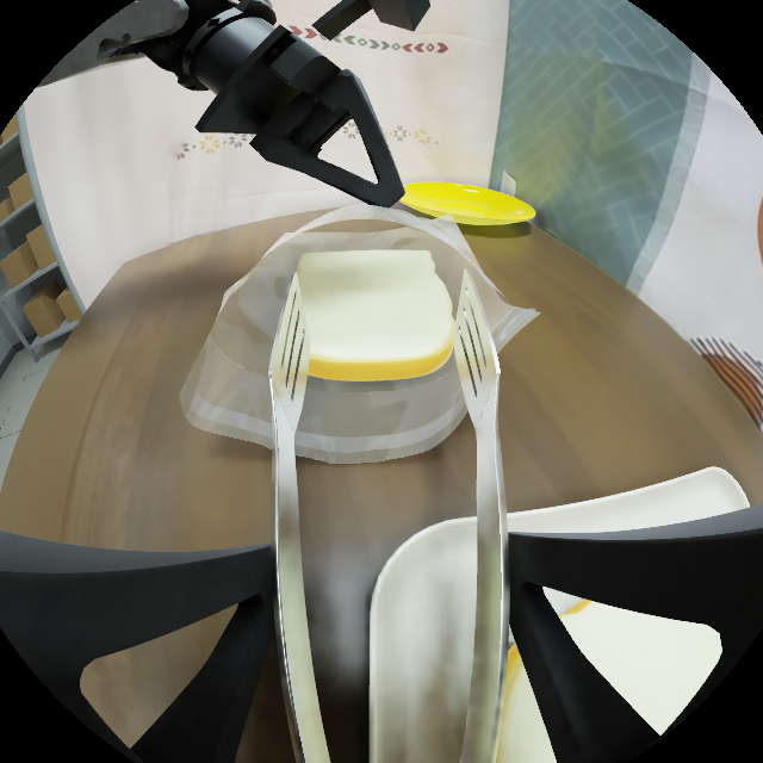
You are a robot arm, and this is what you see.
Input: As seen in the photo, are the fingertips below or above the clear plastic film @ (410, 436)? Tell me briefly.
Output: In the photo, the fingertips are below the clear plastic film @ (410, 436).
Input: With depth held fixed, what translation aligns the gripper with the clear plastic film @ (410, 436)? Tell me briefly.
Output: Correction is 11 millimeters to the right and 24 millimeters up.
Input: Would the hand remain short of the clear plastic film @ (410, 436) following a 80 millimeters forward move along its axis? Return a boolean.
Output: false
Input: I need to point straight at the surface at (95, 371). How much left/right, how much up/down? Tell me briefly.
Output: 225 millimeters to the left and 57 millimeters up to line up with the surface at (95, 371).
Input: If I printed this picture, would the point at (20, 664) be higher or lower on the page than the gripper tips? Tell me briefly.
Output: In the picture, the point at (20, 664) appears lower than the gripper tips.
